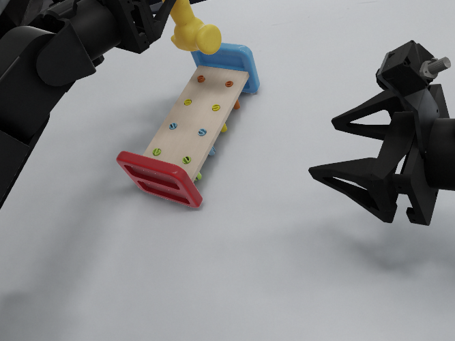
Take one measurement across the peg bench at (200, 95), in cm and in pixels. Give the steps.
Physical span ≈ 25.1 cm
Opposite edges: (152, 194), (227, 42)
Span in the image = √((227 − 152)² + (194 − 42)²) = 169 px
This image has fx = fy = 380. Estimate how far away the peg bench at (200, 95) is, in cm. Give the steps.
Distance from the camera = focal length × physical span / span in the image = 380 × 25.1 / 169 = 56.4 cm
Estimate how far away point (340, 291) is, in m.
0.427
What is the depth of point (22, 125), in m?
0.362
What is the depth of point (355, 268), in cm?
43.7
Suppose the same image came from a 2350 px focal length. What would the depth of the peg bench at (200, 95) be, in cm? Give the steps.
Distance from the camera = focal length × physical span / span in the image = 2350 × 25.1 / 169 = 349.0 cm
